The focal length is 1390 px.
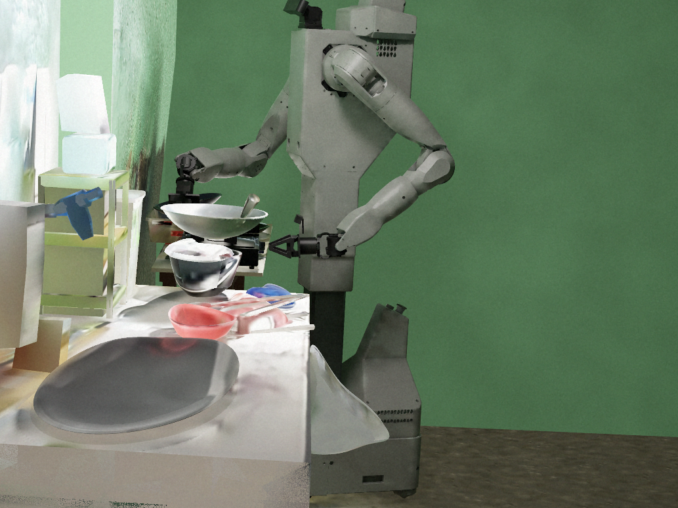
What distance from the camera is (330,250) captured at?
4554 millimetres

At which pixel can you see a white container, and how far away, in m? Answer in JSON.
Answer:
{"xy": [85, 117], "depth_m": 3.436}

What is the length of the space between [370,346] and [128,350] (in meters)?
1.90

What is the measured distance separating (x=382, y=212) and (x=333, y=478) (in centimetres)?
92.6

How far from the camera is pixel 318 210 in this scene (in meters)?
4.71

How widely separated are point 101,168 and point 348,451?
166.7 cm

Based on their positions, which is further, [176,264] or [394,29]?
[394,29]

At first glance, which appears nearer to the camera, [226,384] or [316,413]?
[226,384]

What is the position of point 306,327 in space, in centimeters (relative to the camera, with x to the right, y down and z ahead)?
(-8.0, 18.4, 345.7)

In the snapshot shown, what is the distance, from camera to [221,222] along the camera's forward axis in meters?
4.22

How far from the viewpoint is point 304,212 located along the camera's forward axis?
4824 mm

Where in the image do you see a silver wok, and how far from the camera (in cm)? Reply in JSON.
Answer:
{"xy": [228, 226], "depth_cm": 423.8}

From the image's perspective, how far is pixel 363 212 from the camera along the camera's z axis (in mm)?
4549

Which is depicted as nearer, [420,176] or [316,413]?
[316,413]

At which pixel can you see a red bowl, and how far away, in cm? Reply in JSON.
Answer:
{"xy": [195, 317], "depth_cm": 339.0}

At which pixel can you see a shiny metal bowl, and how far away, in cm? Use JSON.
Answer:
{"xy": [206, 274], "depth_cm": 374.1}

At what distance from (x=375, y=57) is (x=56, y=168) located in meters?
1.46

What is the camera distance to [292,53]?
4.75m

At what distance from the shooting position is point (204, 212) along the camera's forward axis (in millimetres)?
4501

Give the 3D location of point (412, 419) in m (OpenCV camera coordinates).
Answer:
(0.253, 0.568, 4.780)

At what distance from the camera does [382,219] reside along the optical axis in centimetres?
457.6

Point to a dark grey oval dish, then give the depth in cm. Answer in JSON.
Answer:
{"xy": [187, 375], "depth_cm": 293.9}
